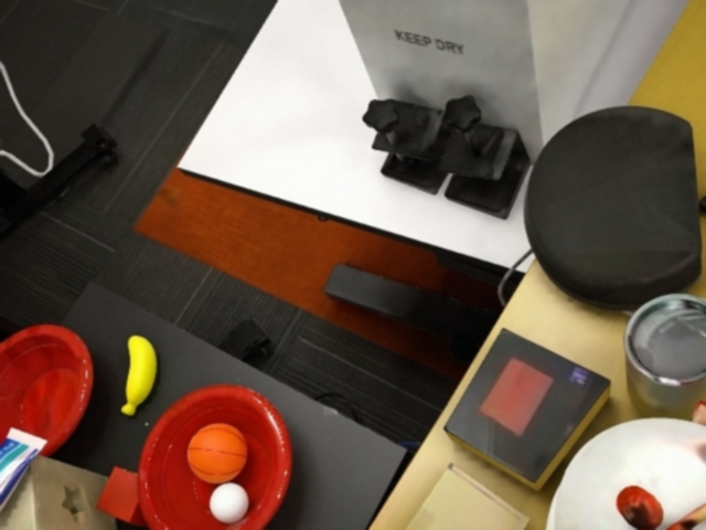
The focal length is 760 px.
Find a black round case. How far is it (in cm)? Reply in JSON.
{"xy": [591, 215], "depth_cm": 74.5}
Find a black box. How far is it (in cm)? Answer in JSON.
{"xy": [514, 390], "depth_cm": 70.3}
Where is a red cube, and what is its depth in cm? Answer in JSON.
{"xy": [125, 506], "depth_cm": 80.6}
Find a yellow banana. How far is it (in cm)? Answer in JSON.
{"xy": [136, 383], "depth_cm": 89.2}
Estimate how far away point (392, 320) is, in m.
1.671
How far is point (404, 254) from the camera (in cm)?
173.2
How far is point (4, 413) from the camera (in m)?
0.942
